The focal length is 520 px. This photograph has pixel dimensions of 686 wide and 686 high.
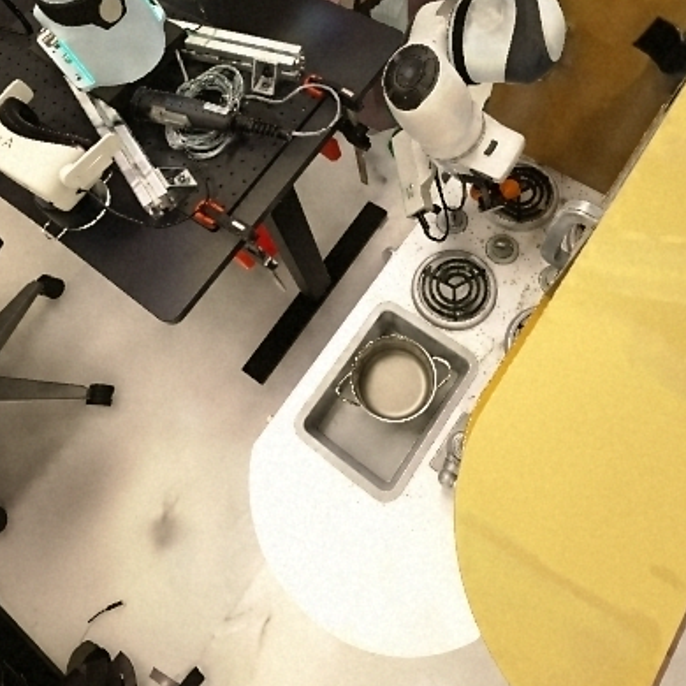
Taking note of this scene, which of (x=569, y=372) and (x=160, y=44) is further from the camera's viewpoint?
(x=160, y=44)

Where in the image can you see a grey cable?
[201,85]

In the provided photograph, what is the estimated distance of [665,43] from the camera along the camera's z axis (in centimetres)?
54.2

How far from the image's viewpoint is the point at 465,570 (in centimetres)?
34.9

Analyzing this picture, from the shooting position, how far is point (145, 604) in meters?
1.328

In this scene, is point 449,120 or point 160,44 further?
point 160,44

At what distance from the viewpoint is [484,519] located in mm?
354

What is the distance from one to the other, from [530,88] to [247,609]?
48.51 inches

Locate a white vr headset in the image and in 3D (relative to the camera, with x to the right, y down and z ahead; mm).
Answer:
(34,160), at (-383, -229, 622)

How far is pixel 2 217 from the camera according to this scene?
1643mm

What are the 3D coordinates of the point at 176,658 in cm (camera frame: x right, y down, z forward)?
(-37.1, 68.7, 129.5)

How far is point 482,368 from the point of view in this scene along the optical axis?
0.795m

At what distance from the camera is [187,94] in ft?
2.544

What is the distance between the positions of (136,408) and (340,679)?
2.605 feet

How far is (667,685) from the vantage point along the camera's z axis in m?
1.174

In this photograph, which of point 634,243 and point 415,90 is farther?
point 415,90

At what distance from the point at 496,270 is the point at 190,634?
1.077m

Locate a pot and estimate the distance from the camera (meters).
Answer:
[403,394], 0.865 meters

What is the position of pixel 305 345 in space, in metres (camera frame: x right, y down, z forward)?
(-0.101, -0.005, 1.427)

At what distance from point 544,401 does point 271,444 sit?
1.685 feet
